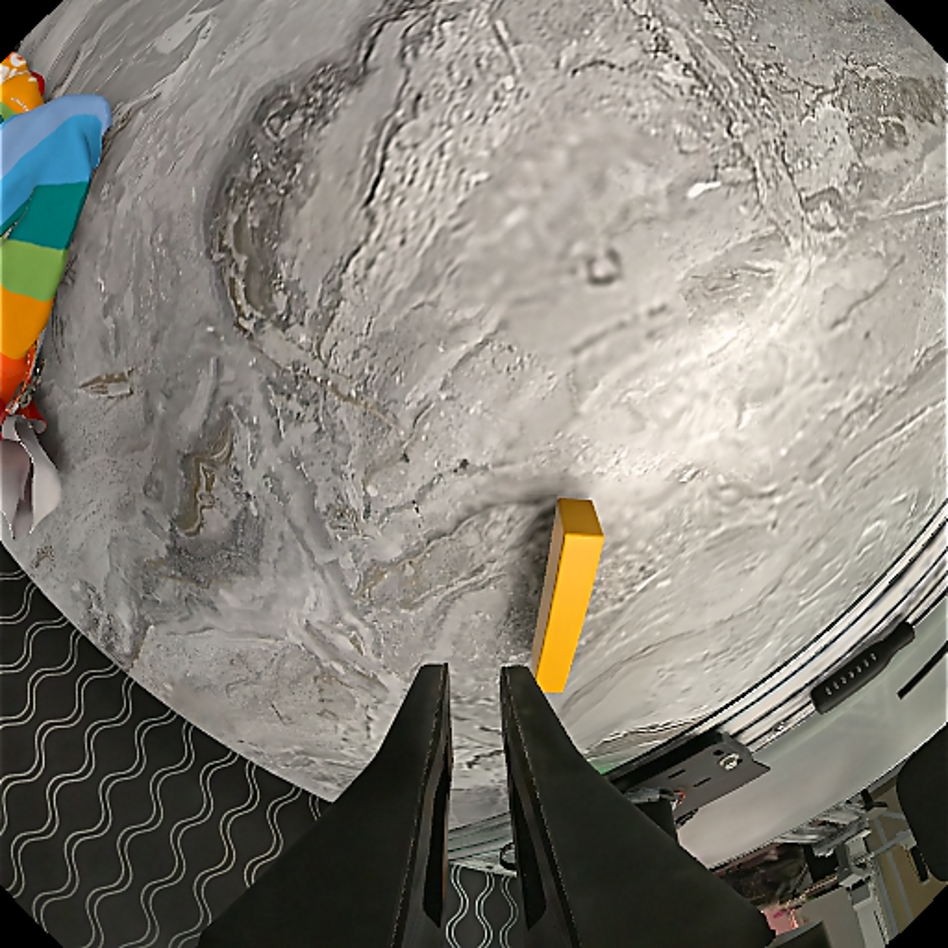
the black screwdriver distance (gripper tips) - 29.2 centimetres.
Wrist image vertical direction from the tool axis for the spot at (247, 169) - Up.
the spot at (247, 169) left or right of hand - Left.
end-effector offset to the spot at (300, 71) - Left by 6.3 centimetres, then up by 18.5 centimetres, then forward by 9.6 centimetres.
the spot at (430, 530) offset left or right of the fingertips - Left by 1.5 centimetres.
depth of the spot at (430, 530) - 18.1 centimetres.
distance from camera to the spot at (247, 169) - 12.3 centimetres.
